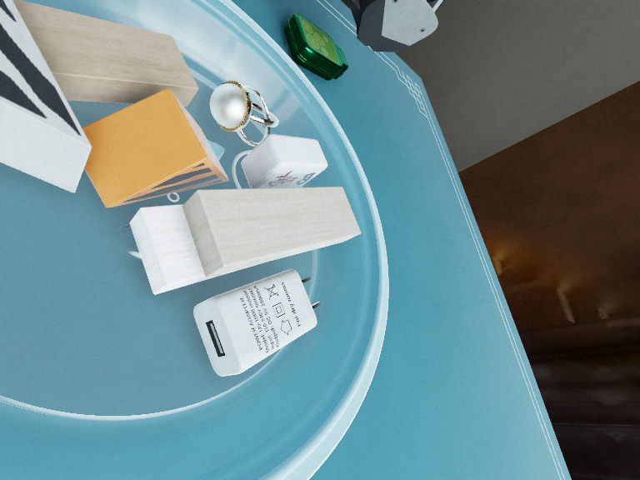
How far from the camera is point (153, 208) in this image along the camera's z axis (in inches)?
4.40

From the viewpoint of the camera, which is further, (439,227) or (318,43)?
(439,227)

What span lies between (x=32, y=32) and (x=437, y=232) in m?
0.347

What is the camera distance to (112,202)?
4.49 inches

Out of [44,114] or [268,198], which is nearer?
[44,114]

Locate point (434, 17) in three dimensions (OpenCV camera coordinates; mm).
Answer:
(81, -157, 217)

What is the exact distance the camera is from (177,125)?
0.384ft

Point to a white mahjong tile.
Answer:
(277, 156)

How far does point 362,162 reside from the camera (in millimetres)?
285

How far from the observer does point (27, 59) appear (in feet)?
0.282

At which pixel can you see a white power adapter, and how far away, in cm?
[244, 322], 11.3 cm

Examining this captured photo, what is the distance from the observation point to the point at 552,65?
137.9cm

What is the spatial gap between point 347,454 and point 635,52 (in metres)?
1.805

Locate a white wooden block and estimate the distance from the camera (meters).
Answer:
[162, 229], 0.111 meters

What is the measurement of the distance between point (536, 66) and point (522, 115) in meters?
0.226

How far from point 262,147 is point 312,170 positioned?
31 millimetres

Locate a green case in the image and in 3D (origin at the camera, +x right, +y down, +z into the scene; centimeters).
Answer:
(319, 45), at (0.0, -16.9, 26.6)

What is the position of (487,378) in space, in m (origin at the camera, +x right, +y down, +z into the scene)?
(0.167, 0.138, 0.304)

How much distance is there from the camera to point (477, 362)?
0.981 ft

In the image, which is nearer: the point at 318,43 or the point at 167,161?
the point at 167,161

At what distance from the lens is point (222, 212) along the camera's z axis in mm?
114

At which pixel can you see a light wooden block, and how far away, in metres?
(267, 228), 0.126 metres

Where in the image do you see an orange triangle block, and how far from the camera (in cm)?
[144, 154], 11.6 cm
